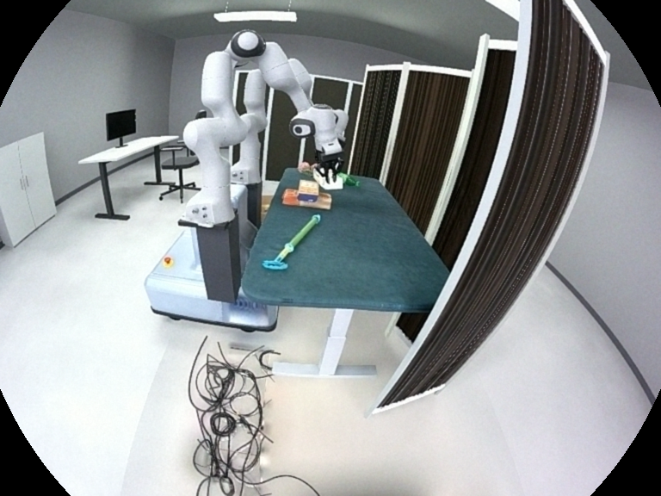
**Question:** Please tell me the depth of the surface at x=172, y=284 as seen from the camera. I need it in centimetres. Just the number.
**Answer:** 107.8

**Question:** Checking: how far is the surface at x=296, y=64 from my camera right now (centimetres)? Just the number.
**Answer:** 97.5

**Question:** What's the z-distance of the surface at x=300, y=171 from the camera (centimetres)? Just the number.
**Answer:** 162.8

